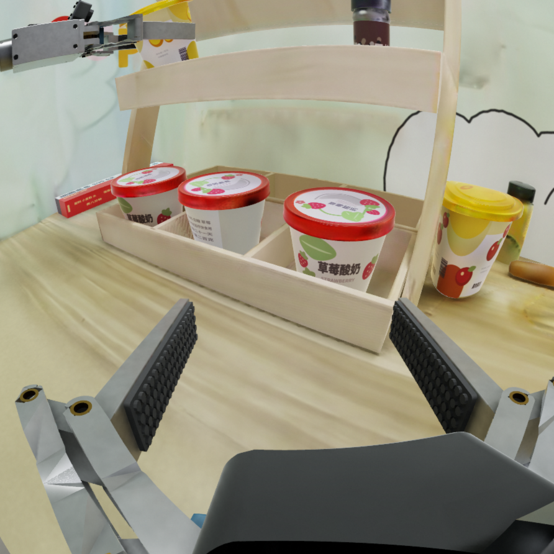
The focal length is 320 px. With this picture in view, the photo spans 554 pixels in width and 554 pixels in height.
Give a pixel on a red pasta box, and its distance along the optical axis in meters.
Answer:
(86, 194), 0.530 meters

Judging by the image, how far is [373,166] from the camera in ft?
1.525

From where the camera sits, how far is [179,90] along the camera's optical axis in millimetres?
302

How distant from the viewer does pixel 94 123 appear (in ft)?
1.768

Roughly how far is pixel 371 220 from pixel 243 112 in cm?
42.7

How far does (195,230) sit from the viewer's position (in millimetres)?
332

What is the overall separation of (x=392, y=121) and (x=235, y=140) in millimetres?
310

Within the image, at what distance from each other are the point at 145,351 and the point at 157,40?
381 mm

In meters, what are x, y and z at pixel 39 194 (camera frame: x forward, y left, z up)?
(0.501, 0.474, 0.158)

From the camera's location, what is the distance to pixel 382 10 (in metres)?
0.204

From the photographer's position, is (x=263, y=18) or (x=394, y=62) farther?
(x=263, y=18)

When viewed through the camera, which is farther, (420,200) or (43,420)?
(420,200)

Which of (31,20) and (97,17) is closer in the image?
(31,20)

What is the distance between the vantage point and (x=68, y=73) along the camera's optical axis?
1.431 ft

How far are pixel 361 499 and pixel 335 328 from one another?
0.250m

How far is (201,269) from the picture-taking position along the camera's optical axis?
319 mm

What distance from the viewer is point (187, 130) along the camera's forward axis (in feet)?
2.067

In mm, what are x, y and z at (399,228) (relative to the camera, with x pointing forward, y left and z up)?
(323, -131, 51)
